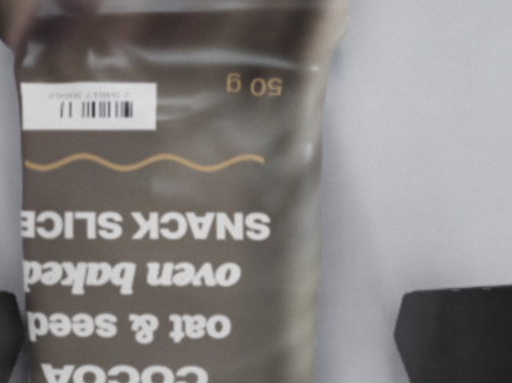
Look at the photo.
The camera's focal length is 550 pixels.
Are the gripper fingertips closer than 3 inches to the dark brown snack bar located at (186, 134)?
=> yes
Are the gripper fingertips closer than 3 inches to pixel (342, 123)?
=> yes
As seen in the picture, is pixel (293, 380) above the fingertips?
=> no
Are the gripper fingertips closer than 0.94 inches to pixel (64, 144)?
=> no
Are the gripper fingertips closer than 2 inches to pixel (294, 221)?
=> yes
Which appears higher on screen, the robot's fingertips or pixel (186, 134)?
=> pixel (186, 134)
